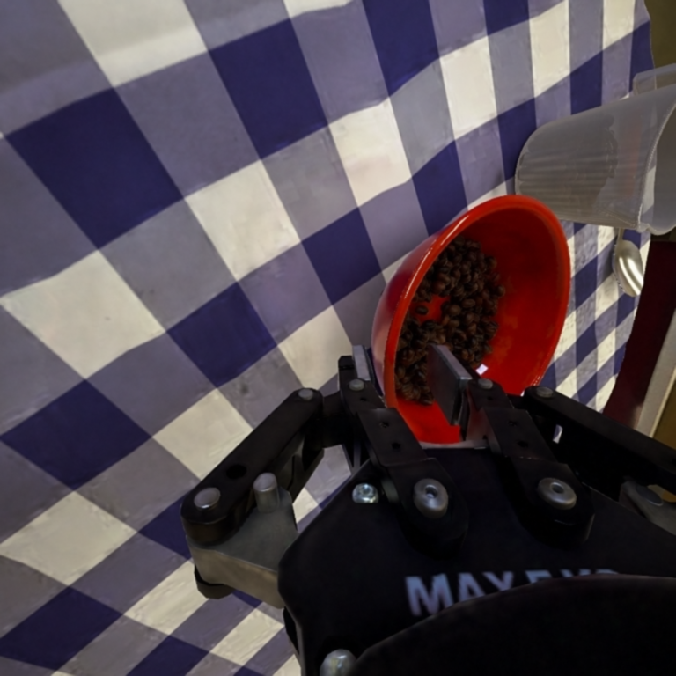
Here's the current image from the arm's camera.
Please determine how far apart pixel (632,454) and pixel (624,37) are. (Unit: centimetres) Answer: 35.0
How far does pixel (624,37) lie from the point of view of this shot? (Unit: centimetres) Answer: 26.8
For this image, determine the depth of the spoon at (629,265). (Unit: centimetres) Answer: 37.4
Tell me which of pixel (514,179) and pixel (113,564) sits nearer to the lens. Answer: pixel (113,564)
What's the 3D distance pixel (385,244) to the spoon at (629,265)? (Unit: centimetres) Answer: 33.0
